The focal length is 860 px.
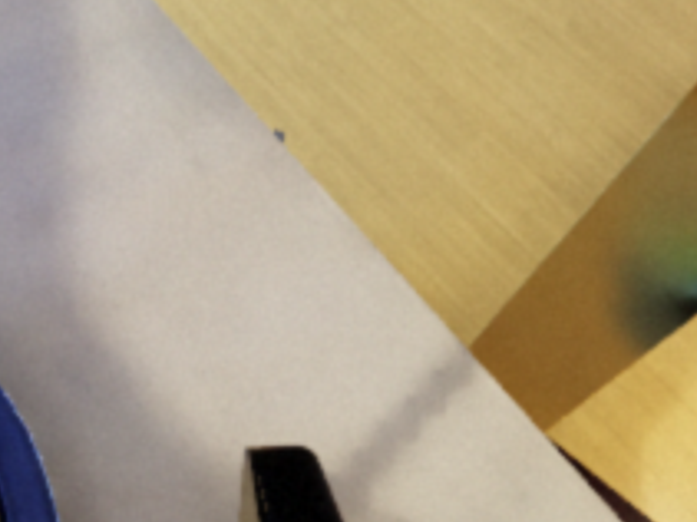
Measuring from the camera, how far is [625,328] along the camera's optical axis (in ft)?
2.116

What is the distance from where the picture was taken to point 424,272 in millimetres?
1107

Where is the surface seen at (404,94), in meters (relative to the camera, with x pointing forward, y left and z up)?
(1.254, -0.058, 0.223)

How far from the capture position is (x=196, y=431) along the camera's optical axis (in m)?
0.135

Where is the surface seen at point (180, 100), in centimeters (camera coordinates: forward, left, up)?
(17.0, 3.4, 3.2)

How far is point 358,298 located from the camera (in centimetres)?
15.7

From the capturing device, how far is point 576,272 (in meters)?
0.641

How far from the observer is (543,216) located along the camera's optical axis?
1.200 m

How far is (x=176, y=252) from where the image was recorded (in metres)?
0.152

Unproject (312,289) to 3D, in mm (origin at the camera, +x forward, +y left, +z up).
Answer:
(155, 8, -5)

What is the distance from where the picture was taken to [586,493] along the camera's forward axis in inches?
5.87

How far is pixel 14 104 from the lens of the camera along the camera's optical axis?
15.9 centimetres
